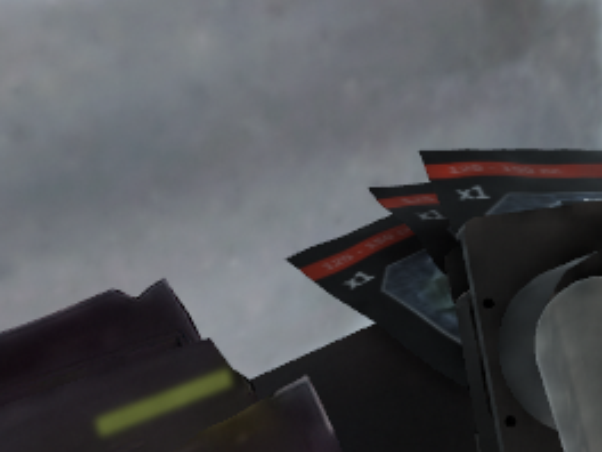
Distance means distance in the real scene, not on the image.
Straight-line distance, the point at (388, 261) to the point at (486, 416): 11.6 inches.
Straight-line distance, the point at (306, 430) to the point at (557, 375): 3.2 inches.
Straight-line distance, the point at (573, 224) to the point at (304, 428): 4.7 inches.
In camera coordinates, the point at (304, 428) has a depth of 9.5 inches.
The point at (388, 261) lies at roughly 22.5 inches from the camera.
